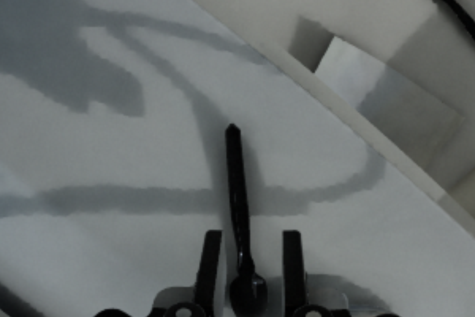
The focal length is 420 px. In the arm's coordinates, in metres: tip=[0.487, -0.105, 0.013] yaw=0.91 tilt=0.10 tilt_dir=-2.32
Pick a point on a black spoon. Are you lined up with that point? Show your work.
Black spoon: at (244, 289)
Spot straight below the gripper: (269, 177)
Gap right in the picture ≈ -0.013 m
Gap up in the picture ≈ -0.066 m
Picture right, in the arm's axes = (cos(yaw), sin(yaw)) = (cos(0.91), sin(0.91)) = (0.614, 0.790)
Picture up, in the arm's axes = (-sin(yaw), cos(yaw)) = (-0.790, 0.614)
Move = gap right · picture right + gap up · picture up = -0.013 · (0.614, 0.790) + (-0.066) · (-0.790, 0.614) = (0.044, -0.051) m
New position = tip + move = (0.487, -0.105) + (0.044, -0.051) = (0.531, -0.156) m
Length of the move = √(0.044² + (-0.051)²) = 0.067 m
Lined up (within 0.02 m)? 0.067 ≥ 0.02, so no
